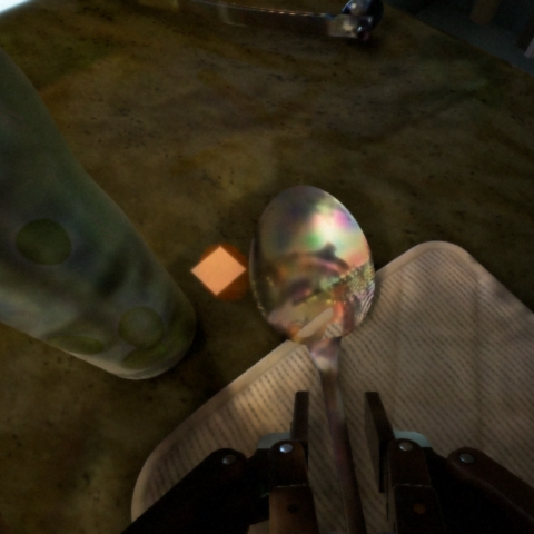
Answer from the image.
Q1. What's the gripper-frame vertical offset between the gripper's line and the metal spoon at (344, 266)? (Unit: cm) Roughly is fine. Write numbers in words.
A1. up: six centimetres

Q2. How far ahead along the tool axis is the metal spoon from the TCP? (Unit: cm) Roughly is fine. Write numbers in words.
A2. five centimetres

Q3. how far the surface at (318, 386) from gripper fingers
(Unit: cm) Roughly is fine. Write numbers in words.
A3. two centimetres

